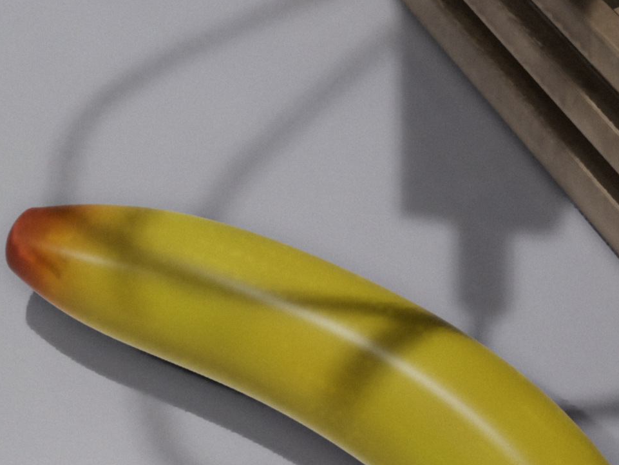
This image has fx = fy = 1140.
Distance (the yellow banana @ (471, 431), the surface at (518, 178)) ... 106 millimeters.
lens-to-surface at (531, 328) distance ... 284 millimeters.
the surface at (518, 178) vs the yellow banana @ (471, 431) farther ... The surface at (518, 178).
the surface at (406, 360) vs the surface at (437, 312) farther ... The surface at (437, 312).
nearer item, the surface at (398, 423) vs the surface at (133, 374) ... The surface at (398, 423).
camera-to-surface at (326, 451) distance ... 260 millimeters.
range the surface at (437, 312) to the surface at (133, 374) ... 76 millimeters.
